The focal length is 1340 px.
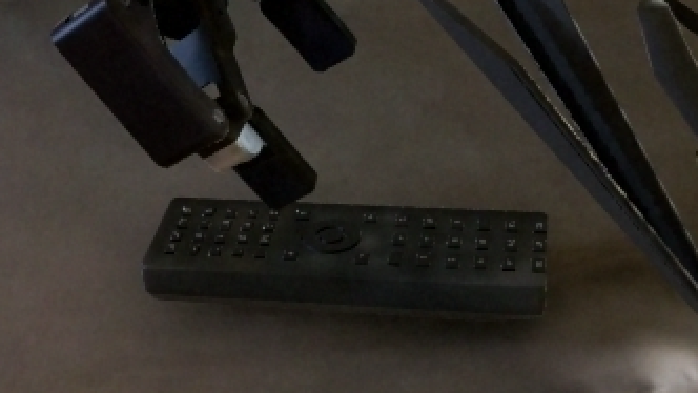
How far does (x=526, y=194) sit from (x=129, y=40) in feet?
0.816

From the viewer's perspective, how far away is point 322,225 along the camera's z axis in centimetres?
54.8

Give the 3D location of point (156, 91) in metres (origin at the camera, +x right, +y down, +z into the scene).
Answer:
(-0.061, -0.033, 0.432)

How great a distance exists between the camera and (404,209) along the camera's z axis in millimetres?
559

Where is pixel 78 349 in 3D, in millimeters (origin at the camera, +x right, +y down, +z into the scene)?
(-111, 63, 550)

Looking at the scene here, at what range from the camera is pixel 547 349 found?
1.783ft

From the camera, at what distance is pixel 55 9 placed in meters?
0.763

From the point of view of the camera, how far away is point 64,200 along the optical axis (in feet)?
2.032

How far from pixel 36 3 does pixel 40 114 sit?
12.5cm

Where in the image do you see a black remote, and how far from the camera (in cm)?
(474, 255), 52.7 cm

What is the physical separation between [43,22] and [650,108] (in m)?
0.333

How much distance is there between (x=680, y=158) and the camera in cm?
64.3

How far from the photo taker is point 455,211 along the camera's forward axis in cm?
55.5

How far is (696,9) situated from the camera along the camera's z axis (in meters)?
0.762
